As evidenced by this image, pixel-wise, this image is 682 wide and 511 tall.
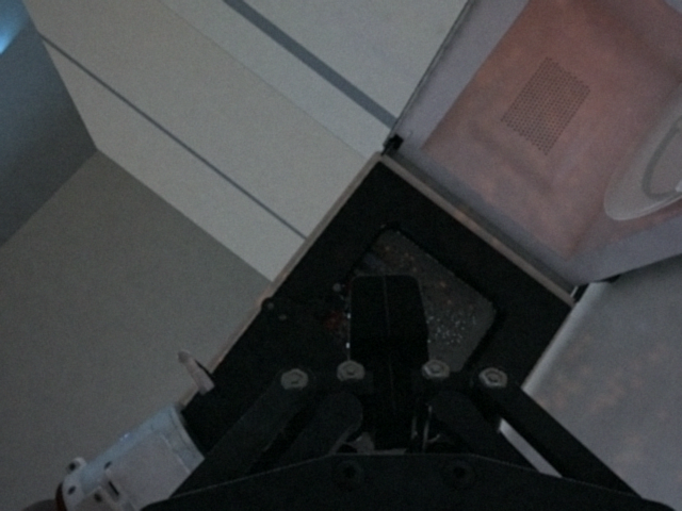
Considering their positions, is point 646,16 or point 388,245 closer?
point 388,245

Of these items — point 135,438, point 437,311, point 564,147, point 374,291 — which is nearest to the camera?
point 374,291

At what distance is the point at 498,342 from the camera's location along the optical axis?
57.4 cm

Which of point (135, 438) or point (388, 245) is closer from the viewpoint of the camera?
point (135, 438)

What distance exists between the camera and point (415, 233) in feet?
1.92

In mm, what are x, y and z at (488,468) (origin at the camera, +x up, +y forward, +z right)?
(-33, 94, 23)

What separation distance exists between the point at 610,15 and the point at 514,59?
0.407ft

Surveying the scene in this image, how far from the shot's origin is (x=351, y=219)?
1.889 feet

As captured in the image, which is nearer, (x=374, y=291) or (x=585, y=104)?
(x=374, y=291)

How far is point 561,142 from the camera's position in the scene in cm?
63.0

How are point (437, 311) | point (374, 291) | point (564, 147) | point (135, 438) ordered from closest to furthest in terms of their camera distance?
point (374, 291) < point (135, 438) < point (437, 311) < point (564, 147)

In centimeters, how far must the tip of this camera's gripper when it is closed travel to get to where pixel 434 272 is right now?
45.7

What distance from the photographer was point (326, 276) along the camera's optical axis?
56.4 centimetres

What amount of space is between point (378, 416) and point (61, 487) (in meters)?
0.32

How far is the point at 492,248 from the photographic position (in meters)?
0.59

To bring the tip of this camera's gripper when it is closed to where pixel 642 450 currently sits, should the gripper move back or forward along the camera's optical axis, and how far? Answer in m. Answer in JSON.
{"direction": "forward", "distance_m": 0.234}

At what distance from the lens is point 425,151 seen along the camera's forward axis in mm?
591

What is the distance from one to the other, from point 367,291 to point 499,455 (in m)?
0.05

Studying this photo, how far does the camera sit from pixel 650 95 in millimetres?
652

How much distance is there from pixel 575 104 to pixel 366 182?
9.79 inches

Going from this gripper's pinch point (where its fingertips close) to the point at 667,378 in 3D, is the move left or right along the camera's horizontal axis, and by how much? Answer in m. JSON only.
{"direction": "right", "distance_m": 0.209}

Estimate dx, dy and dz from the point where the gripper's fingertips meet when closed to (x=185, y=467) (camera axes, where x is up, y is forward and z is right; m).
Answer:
(-0.075, 0.091, -0.070)

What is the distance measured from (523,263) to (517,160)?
0.348ft

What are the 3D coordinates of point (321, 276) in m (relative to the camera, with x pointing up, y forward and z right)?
(-0.019, 0.564, -0.018)

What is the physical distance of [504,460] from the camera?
9.8cm

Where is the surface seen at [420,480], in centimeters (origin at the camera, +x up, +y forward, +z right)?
(-3.4, 9.3, 1.2)

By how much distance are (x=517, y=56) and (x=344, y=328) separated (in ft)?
1.10
